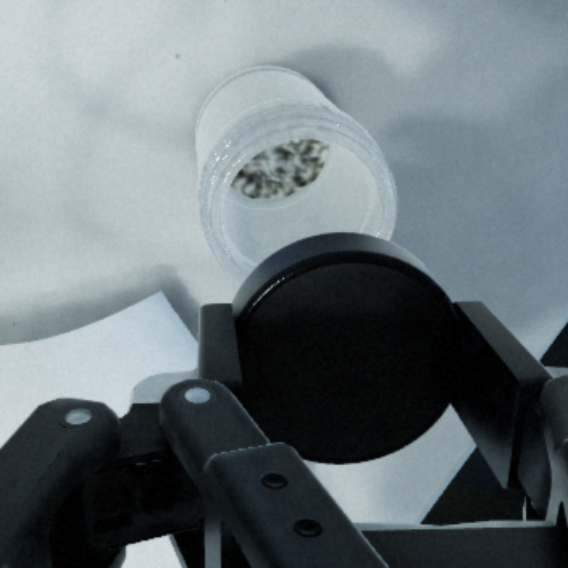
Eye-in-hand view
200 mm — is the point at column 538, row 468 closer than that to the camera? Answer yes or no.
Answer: yes
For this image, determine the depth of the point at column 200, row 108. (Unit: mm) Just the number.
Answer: 264
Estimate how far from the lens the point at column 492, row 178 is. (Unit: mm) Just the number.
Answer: 286
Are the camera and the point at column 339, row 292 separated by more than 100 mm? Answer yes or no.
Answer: yes
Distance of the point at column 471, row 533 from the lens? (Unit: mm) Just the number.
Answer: 98
